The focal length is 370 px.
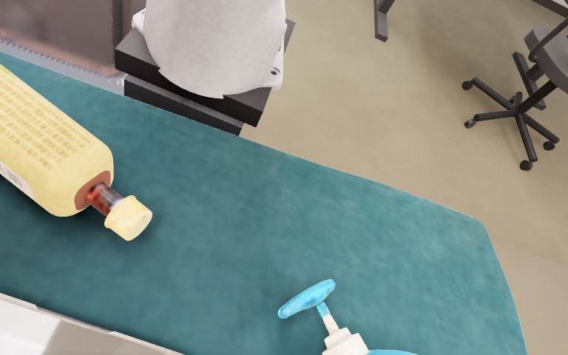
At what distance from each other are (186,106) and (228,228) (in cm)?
15.8

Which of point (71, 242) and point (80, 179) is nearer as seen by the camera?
point (80, 179)

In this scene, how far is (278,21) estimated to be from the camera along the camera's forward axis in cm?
38.0

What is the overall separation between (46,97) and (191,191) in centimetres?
16.9

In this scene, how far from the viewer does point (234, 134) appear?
1.446 ft

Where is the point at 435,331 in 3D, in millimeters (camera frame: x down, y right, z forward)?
(155, 153, 370)

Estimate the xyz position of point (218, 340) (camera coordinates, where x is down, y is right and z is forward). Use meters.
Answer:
(0.131, -0.052, 0.295)

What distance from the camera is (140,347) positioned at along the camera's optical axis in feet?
0.865

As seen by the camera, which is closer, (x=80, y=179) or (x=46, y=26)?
(x=80, y=179)

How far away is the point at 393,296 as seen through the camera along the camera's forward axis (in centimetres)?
37.5

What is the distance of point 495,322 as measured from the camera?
40.3 cm

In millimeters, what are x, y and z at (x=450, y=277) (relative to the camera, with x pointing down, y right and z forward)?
(113, 188, 415)

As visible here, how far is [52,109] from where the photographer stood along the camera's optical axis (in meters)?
0.291

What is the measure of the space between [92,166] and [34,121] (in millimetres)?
54

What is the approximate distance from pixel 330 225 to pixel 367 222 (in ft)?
0.159

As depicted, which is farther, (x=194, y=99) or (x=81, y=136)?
(x=194, y=99)

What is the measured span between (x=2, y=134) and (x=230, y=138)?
0.206 meters

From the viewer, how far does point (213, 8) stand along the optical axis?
33.9 centimetres

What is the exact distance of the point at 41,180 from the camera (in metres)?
0.262

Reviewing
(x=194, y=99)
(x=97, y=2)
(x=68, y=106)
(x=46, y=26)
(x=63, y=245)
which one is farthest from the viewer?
(x=46, y=26)

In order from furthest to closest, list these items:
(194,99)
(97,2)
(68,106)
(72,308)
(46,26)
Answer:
1. (46,26)
2. (97,2)
3. (194,99)
4. (68,106)
5. (72,308)

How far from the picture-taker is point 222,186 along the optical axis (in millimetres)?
376

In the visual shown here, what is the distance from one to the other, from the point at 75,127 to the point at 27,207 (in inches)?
3.10
